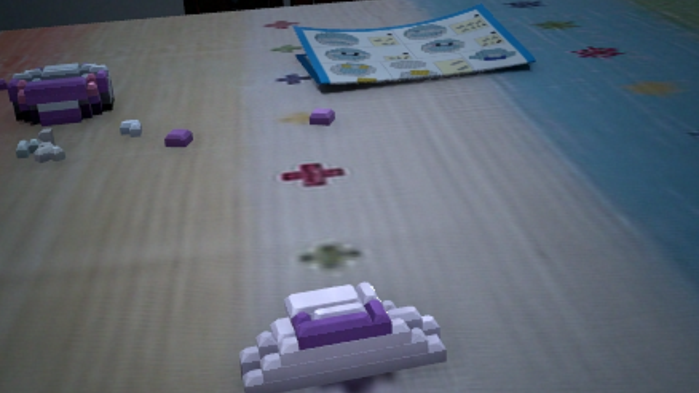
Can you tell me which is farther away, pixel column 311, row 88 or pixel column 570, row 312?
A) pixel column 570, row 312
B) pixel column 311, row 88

B) pixel column 311, row 88

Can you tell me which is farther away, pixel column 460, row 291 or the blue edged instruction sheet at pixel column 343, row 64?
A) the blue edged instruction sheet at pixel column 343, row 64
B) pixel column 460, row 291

A) the blue edged instruction sheet at pixel column 343, row 64

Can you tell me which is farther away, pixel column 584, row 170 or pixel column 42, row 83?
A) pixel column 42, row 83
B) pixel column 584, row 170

A) pixel column 42, row 83

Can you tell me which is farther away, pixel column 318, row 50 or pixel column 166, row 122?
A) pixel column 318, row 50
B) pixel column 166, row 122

A) pixel column 318, row 50

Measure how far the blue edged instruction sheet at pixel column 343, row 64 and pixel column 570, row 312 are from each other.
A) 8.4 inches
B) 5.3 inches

A) 8.4 inches

